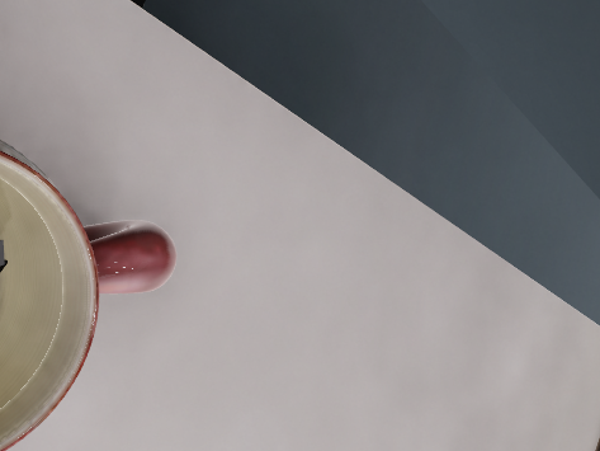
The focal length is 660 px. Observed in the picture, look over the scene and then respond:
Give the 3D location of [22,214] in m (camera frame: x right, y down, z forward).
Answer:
(-0.089, -0.004, 0.209)

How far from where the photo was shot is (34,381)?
173 millimetres

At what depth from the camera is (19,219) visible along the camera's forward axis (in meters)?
0.212

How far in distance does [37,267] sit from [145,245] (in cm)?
3.8

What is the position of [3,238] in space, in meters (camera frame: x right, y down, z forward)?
(-0.106, 0.005, 0.230)

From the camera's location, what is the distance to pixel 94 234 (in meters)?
0.235

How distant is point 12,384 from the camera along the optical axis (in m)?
0.196

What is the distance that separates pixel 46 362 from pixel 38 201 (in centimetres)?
4.4

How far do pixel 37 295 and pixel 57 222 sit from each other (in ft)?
0.165

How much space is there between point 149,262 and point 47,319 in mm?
36

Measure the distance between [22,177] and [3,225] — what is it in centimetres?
7.2

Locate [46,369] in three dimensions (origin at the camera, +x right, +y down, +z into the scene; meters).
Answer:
(-0.069, 0.039, 0.174)

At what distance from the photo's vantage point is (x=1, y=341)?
8.56 inches

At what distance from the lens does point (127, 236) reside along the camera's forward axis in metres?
0.206

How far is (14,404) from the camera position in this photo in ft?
0.556

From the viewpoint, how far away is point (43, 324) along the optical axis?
204 mm

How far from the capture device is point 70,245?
175 millimetres
